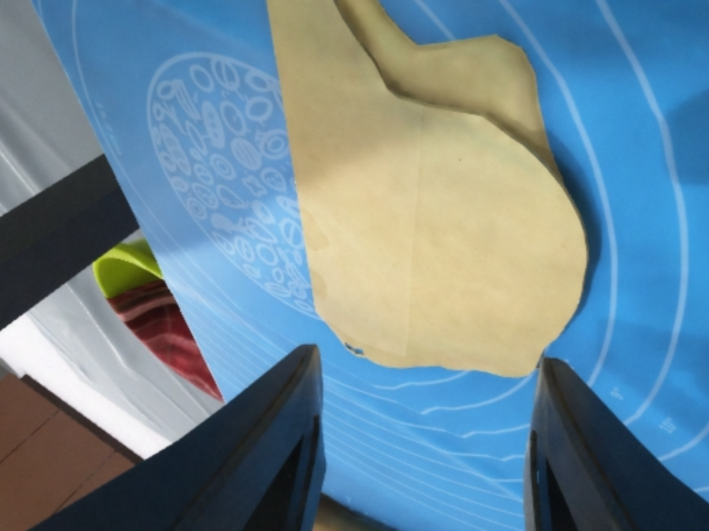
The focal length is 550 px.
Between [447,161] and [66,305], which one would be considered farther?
[66,305]

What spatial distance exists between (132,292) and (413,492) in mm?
605

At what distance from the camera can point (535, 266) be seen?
0.114 meters

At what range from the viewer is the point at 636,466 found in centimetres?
6.1

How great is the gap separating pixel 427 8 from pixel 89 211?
0.369 m

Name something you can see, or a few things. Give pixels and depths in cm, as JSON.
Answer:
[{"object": "flattened dough sheet", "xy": [446, 176], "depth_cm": 11.1}]

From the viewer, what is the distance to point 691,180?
85 millimetres

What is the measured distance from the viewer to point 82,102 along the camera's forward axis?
197 mm

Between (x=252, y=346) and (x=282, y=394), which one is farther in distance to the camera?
(x=252, y=346)

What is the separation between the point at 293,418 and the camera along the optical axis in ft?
0.269

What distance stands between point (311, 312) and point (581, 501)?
0.480 feet

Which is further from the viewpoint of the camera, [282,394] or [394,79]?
[394,79]

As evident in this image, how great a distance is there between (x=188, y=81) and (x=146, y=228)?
103 millimetres

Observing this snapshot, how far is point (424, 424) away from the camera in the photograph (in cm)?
20.9

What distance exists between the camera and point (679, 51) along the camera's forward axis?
0.238 ft

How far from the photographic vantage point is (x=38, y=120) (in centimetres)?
78.1

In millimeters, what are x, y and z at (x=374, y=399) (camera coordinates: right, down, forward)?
(9, 53, 221)

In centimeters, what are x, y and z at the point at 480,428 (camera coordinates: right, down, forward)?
(4.3, 5.5, 18.5)
